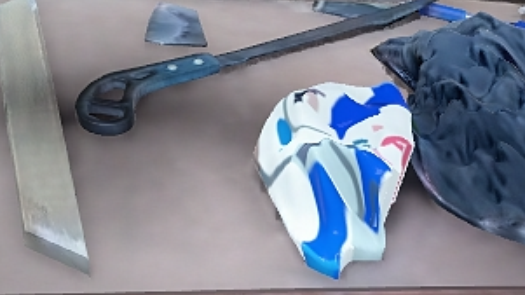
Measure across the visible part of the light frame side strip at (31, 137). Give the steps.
Physical span ≈ 3.1 cm
Edge pixels: (8, 142), (62, 131)
Span in the image = √((62 - 8)² + (142 - 131)²) = 55 px
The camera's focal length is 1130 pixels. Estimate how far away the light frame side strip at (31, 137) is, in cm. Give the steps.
Distance from the camera = focal length · physical span / span in the image = 1130 · 3.1 / 55 = 63.7 cm
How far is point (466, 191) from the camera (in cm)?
66.2
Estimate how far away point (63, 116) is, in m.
0.679
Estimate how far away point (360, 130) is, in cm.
63.9
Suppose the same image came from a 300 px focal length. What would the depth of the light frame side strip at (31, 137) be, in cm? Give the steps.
Distance from the camera = focal length · physical span / span in the image = 300 · 3.1 / 55 = 16.9 cm
